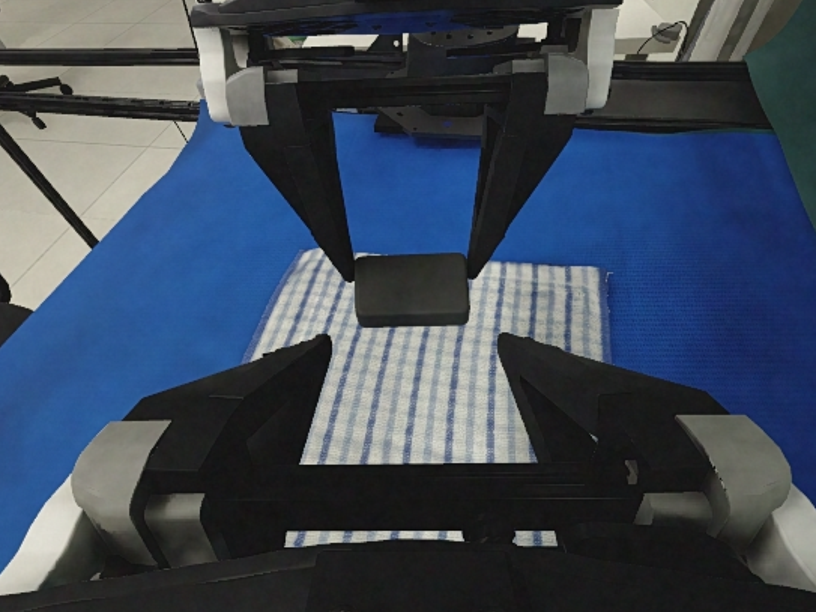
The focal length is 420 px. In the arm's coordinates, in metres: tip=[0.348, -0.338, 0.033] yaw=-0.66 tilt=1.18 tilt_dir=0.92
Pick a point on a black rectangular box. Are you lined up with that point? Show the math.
Black rectangular box: at (417, 278)
Spot straight below the gripper: (419, 456)
Gap right in the picture ≈ 0.001 m
Gap up in the picture ≈ 0.043 m
Picture right, in the arm's axes = (cos(yaw), sin(yaw)) = (cos(-0.66), sin(-0.66)) = (0.790, -0.613)
Picture up, in the arm's axes = (-sin(yaw), cos(yaw)) = (0.613, 0.790)
Move = gap right · picture right + gap up · picture up = 0.001 · (0.790, -0.613) + 0.043 · (0.613, 0.790) = (0.027, 0.033) m
New position = tip + move = (0.348, -0.338) + (0.027, 0.033) = (0.375, -0.305) m
Length of the move = √(0.027² + 0.033²) = 0.043 m
Lined up (within 0.02 m)? 0.043 ≥ 0.02, so no
